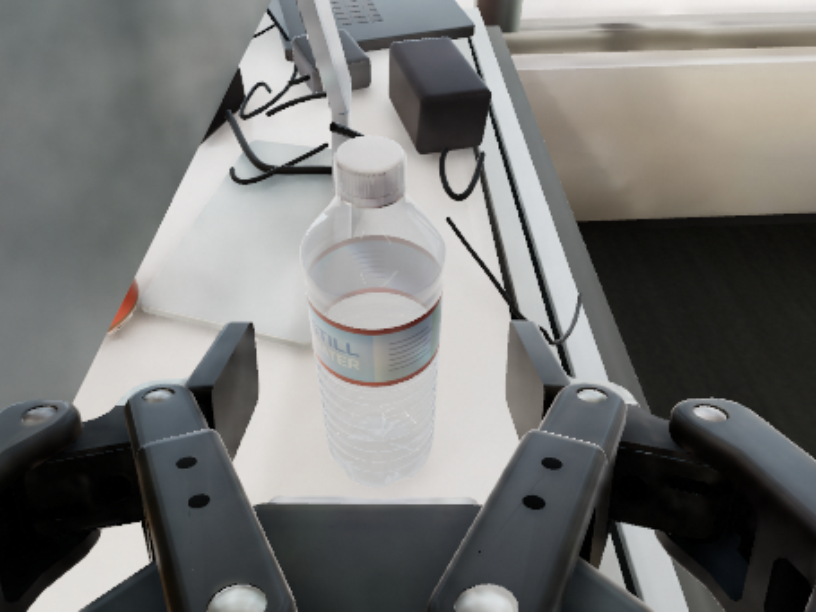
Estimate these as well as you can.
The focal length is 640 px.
What advance is still needed to bring the fingertips level with pixel (43, 43)? I need it in m. Return JSON.
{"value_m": 0.105}

Side offset from my fingertips to the black box seen at (454, 112)? I need it in m. Return JSON. Use signs: + is right.
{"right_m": 0.057}

nearest to the jaws — pixel (454, 246) or the water bottle seen at (390, 302)? Return JSON.
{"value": "water bottle seen at (390, 302)"}

Which way and how far, horizontally and vertically, to line the fingers up with pixel (43, 43)? I need it in m. Return JSON. Count right and down as positive.
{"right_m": -0.128, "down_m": -0.076}

In the picture from the camera on the wrist, what's the up/down difference between the black box seen at (454, 112) and the gripper's direction line? I need it in m. Return JSON. Positive means down.
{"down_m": -0.030}

At what distance from the camera does the black box seen at (454, 112) appear? I need it in m. Return JSON.
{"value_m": 0.573}

